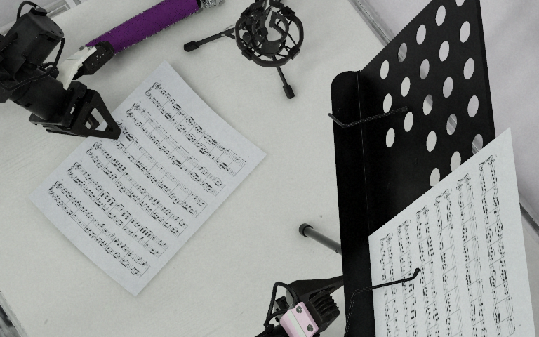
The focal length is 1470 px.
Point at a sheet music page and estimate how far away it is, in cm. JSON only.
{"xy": [133, 206], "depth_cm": 211.9}
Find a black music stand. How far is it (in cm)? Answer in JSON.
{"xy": [368, 172], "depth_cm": 167.6}
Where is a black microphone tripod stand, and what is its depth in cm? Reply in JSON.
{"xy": [258, 25], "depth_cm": 206.9}
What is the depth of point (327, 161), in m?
2.189
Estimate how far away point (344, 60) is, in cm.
226.5
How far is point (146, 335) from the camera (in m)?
2.046
